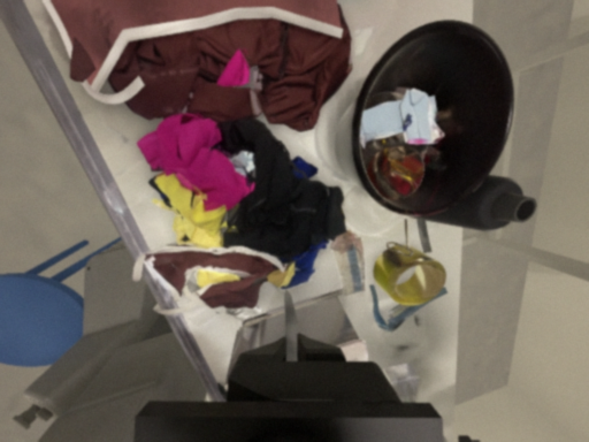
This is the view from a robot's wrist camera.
Operator: distance from camera to the light blue fabric strips at (373,126)? Answer in cm.
Robot: 20.7
Operator: From where the camera sits, does the point at (191,127) lie nearer than the yellow tape roll at (385,264)?
Robot: yes
Operator: Depth order question: does the point at (343,313) come after the black fabric scraps at (284,229) going away from the camera?
Robot: yes
Operator: Less than 40 cm between the lens and the black bucket at (483,127)?
Robot: yes
